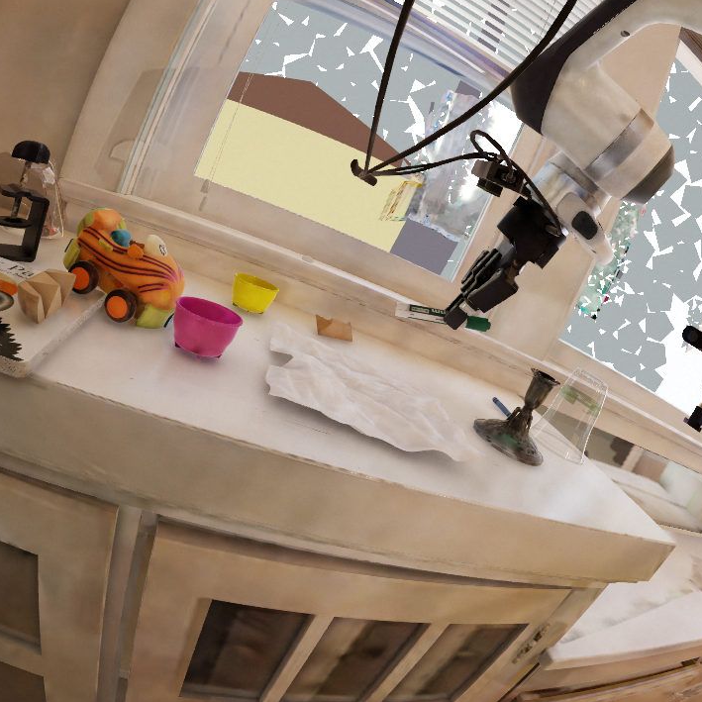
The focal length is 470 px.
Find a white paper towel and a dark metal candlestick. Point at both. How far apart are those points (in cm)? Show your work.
White paper towel: pixel (310, 373), depth: about 40.7 cm
Dark metal candlestick: pixel (508, 441), depth: about 49.3 cm
Gap in the image plane: about 21.9 cm
Depth gap = 49.3 - 40.7 = 8.6 cm
Distance = sqrt(gap in the image plane^2 + depth gap^2) = sqrt(21.9^2 + 8.6^2) = 23.5 cm
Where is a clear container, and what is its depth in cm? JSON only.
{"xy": [568, 412], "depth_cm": 57.3}
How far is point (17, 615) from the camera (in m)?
0.357
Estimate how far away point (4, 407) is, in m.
0.251
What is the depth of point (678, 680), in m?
0.696
